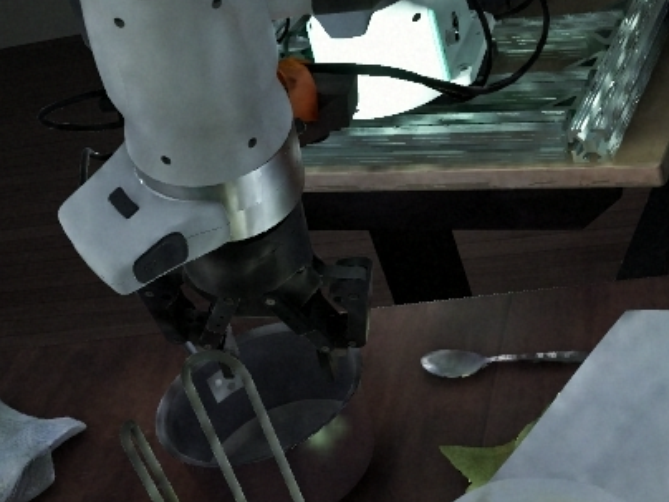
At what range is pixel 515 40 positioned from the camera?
1.366 m

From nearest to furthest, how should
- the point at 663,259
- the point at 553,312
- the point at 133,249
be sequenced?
the point at 133,249 → the point at 553,312 → the point at 663,259

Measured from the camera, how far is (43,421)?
3.611 ft

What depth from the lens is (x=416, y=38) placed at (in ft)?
4.075

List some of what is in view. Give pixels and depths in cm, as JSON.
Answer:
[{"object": "silver spoon", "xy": [472, 362], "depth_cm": 99.5}, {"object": "metal wire rack", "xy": [282, 458], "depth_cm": 64.2}]

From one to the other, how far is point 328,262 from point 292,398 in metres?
1.672

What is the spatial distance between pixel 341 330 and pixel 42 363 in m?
0.498

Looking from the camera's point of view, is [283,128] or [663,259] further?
[663,259]

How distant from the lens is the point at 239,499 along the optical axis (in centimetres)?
66.4

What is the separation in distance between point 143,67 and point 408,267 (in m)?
0.815

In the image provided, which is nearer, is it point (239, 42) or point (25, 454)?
point (239, 42)

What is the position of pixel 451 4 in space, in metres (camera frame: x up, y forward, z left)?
(0.258, 1.308, -0.122)

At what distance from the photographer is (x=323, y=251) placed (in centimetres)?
271.7

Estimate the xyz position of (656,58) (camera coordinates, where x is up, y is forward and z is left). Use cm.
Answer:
(19.9, 128.5, -33.3)

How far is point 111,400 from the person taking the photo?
3.649 ft

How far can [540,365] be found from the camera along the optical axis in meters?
0.971

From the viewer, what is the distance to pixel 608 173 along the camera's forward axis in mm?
1158

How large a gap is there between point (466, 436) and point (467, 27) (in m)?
0.570
